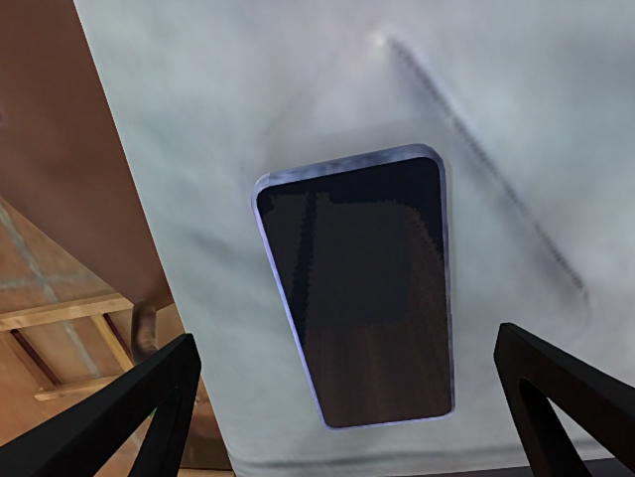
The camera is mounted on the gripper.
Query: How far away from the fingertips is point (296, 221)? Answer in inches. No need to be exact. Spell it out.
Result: Two inches.
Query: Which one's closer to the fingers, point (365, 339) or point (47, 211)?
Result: Point (365, 339).
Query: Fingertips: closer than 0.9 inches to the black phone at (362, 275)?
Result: No.
